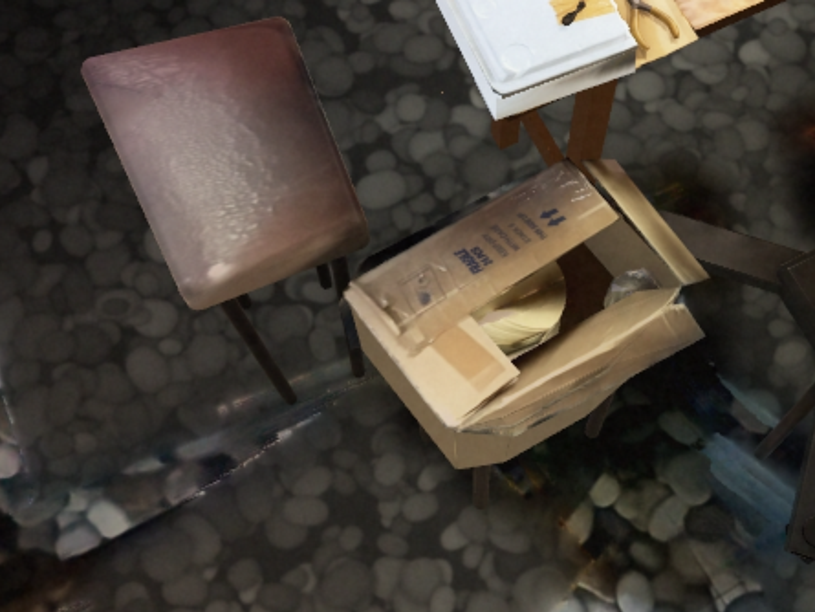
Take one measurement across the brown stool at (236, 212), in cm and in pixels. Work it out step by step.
True size ≈ 26.4 cm
Edges: (159, 243), (345, 169)
Size in pixels = √((345 - 159)² + (243 - 169)²) = 200 px
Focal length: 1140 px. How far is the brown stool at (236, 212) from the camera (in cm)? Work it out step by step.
Depth = focal length × true size / size in pixels = 1140 × 26.4 / 200 = 150.5 cm
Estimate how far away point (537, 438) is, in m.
1.688
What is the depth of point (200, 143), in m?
1.549
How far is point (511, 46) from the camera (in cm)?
145.3
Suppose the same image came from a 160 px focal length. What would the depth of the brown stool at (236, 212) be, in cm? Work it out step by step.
Depth = focal length × true size / size in pixels = 160 × 26.4 / 200 = 21.1 cm
